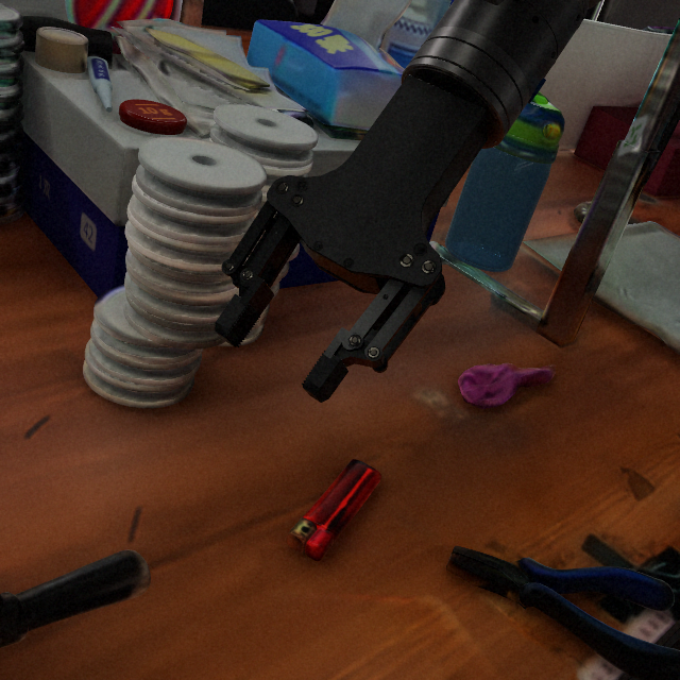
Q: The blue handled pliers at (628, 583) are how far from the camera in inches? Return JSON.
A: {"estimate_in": 16.9}
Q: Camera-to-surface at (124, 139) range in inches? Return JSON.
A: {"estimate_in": 19.8}
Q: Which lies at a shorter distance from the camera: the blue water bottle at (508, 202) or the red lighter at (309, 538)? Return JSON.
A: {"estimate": "red lighter"}
